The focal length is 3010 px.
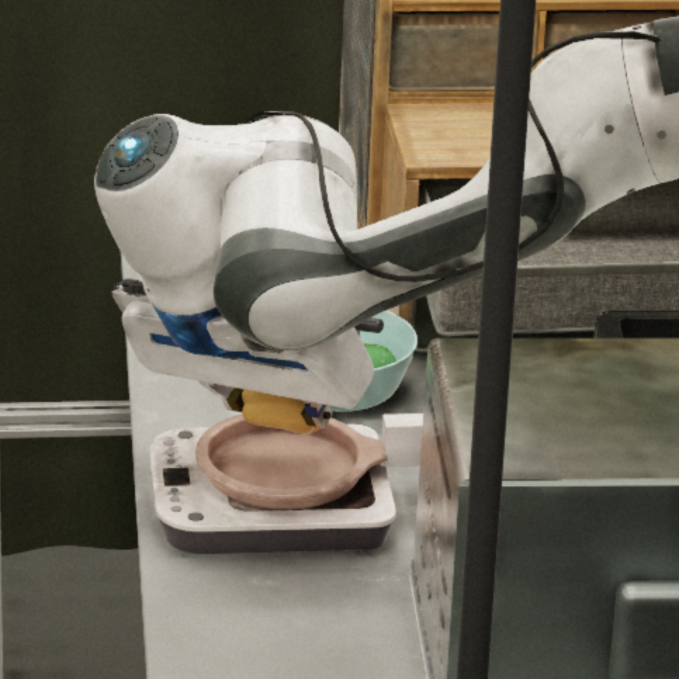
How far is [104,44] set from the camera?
2881 mm

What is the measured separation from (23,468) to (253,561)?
2.793 ft

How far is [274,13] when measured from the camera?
288.6 cm

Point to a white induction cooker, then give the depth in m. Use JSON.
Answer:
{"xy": [182, 481], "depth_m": 2.305}

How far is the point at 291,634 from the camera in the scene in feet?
7.158

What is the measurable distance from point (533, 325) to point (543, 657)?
0.463 meters

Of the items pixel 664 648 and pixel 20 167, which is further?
pixel 20 167

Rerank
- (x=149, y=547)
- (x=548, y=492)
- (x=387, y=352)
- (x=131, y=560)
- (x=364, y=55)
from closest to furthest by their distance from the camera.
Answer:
(x=548, y=492), (x=149, y=547), (x=387, y=352), (x=364, y=55), (x=131, y=560)

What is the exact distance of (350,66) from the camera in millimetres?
2760

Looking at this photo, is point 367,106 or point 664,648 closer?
point 664,648

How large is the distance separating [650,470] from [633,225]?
2.122 feet

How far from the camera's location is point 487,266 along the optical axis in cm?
154.0

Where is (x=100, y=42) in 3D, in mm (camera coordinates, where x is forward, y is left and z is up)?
(2881, 229, 284)

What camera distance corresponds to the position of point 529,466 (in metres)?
1.974

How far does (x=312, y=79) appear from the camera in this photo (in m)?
2.907

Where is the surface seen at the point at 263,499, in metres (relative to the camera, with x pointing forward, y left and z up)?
(2.268, 0.057, -0.121)

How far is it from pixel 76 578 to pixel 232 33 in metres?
1.157

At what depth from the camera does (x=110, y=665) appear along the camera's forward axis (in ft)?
12.059
